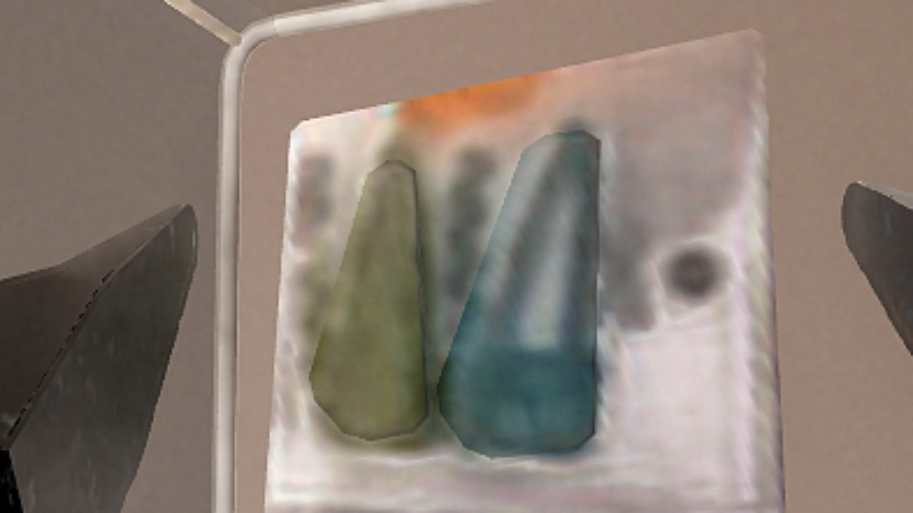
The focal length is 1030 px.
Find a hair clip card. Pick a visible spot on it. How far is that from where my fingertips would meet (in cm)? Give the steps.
Where the fingertips would meet: pixel (508, 198), depth ≈ 13.2 cm
Hair clip card: pixel (584, 224), depth ≈ 13.4 cm
Forward = object depth - fingertip depth = 13.4 - 13.2 = 0.2 cm
Right of the fingertips ≈ 1.0 cm
Down from the fingertips ≈ 0.3 cm
Total distance = √(forward² + right² + down²) = √(0.2² + 1.0² + 0.3²) = 1.1 cm
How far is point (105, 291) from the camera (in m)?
0.09
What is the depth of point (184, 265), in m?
0.12
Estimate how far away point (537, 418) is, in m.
0.13
